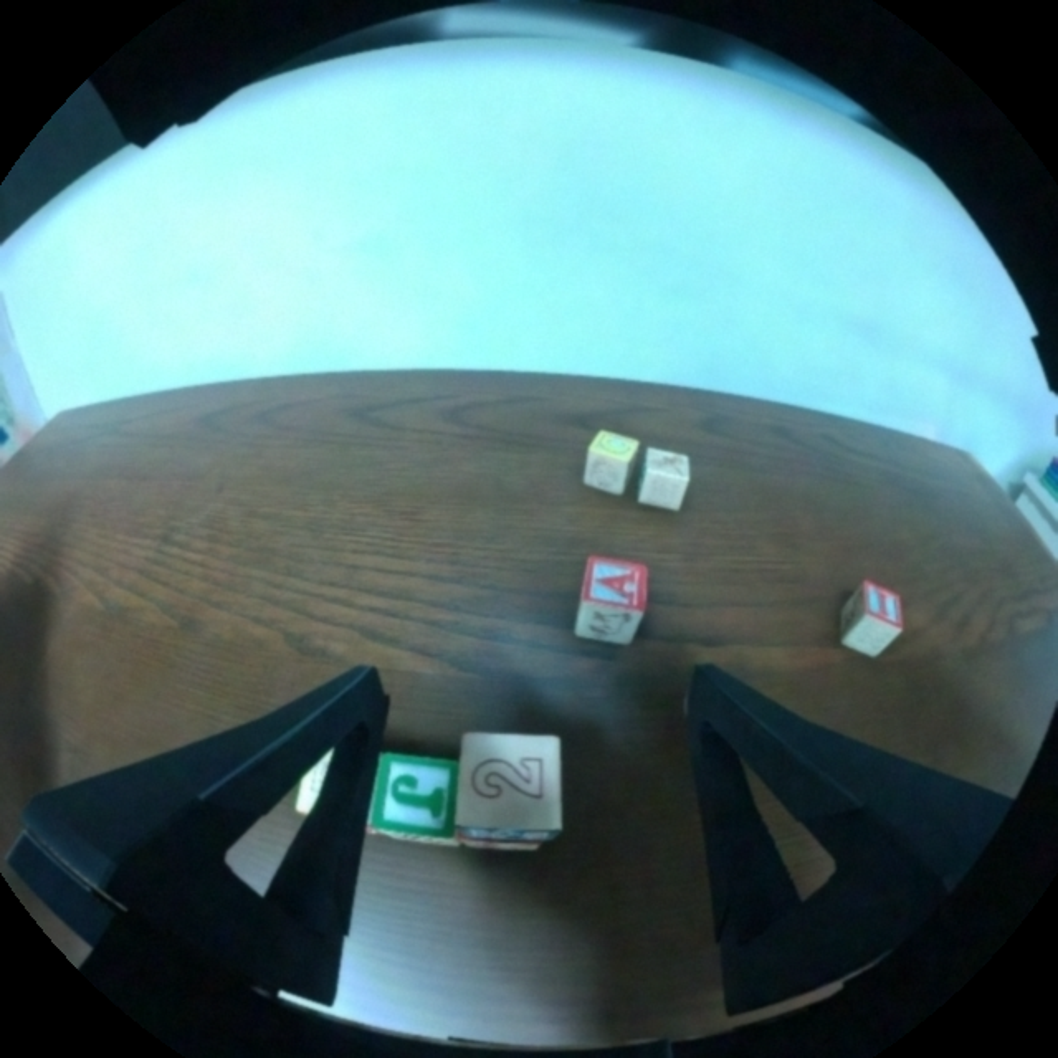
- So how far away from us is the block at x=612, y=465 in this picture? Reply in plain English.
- The photo places the block at x=612, y=465 at a depth of 28.9 cm.
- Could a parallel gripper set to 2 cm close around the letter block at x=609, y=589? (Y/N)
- N
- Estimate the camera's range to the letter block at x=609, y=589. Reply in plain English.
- The depth at the letter block at x=609, y=589 is 20.3 cm.
